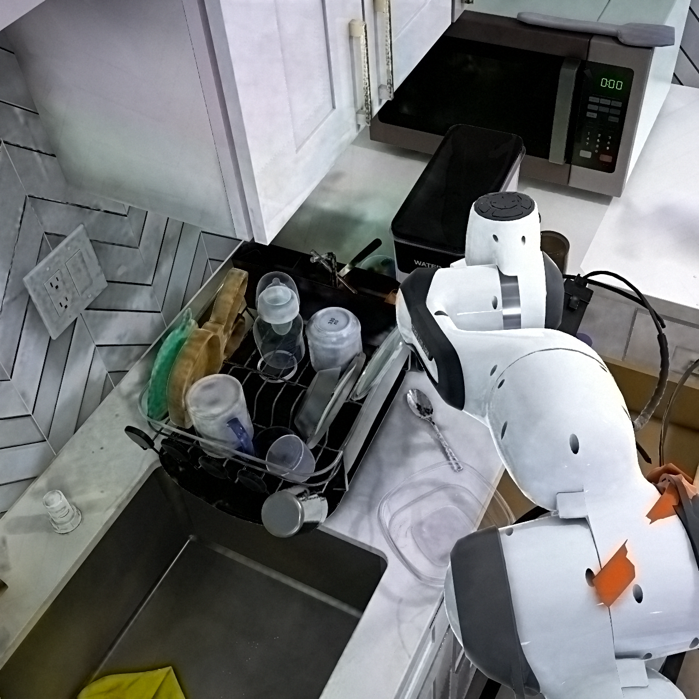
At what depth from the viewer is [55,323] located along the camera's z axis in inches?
47.60

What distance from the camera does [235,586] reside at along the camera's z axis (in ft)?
4.57

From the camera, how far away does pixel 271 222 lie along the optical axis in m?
1.03

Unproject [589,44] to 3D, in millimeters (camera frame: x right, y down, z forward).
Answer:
(405, -515, 1405)

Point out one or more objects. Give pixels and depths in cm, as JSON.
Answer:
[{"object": "cabinet door", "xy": [320, 55], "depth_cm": 102.6}, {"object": "grey dish", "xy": [313, 395], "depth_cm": 117.1}, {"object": "black-topped container", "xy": [446, 192], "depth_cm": 126.3}, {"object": "dish drying rack", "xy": [250, 480], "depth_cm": 109.9}]

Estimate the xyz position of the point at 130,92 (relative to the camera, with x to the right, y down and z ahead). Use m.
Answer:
(-0.252, -0.296, 0.958)

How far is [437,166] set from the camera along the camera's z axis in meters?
1.31

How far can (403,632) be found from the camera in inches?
42.63

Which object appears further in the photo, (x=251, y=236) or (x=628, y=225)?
(x=628, y=225)

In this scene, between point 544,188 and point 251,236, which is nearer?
point 251,236

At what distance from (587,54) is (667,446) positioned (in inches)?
27.39

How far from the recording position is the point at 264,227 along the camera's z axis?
1.02 metres

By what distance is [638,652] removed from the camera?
1.859 feet

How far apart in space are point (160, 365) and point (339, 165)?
766 millimetres

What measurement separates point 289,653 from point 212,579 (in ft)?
0.62

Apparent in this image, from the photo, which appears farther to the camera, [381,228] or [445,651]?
[381,228]

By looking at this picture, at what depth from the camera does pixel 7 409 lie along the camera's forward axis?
3.881 ft

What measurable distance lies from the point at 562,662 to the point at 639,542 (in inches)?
3.80
